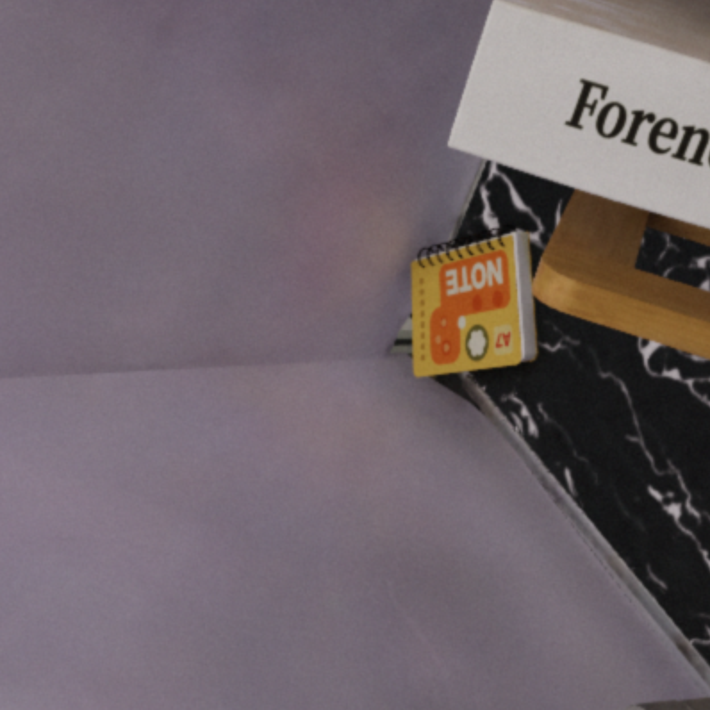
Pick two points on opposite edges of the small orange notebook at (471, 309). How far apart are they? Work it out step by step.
True size ~ 8.4 cm
Opposite edges: (466, 237), (476, 369)
Size in the image = sqrt((476 - 466)**2 + (369 - 237)**2) = 132 px
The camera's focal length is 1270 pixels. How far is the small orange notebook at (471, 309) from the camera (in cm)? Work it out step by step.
Distance from the camera = focal length * true size / size in the image = 1270 * 8.4 / 132 = 80.8 cm
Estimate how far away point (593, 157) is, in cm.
35.4
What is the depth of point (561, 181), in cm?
35.9
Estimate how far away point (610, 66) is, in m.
0.343
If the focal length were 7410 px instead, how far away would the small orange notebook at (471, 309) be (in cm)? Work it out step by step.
Distance from the camera = focal length * true size / size in the image = 7410 * 8.4 / 132 = 471.5 cm
